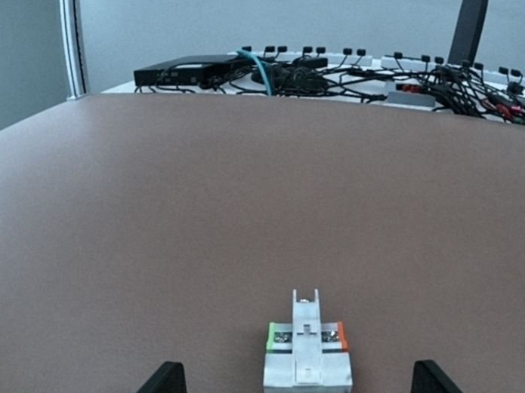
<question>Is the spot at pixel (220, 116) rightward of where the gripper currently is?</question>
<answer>no</answer>
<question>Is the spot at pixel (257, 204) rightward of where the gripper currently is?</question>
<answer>no</answer>
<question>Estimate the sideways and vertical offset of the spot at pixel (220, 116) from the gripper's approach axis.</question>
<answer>121 millimeters left, 200 millimeters up</answer>
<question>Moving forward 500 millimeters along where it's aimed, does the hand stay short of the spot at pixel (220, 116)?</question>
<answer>no</answer>
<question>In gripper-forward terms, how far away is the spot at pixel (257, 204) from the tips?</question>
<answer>157 millimeters</answer>
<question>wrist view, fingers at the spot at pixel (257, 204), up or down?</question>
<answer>up</answer>
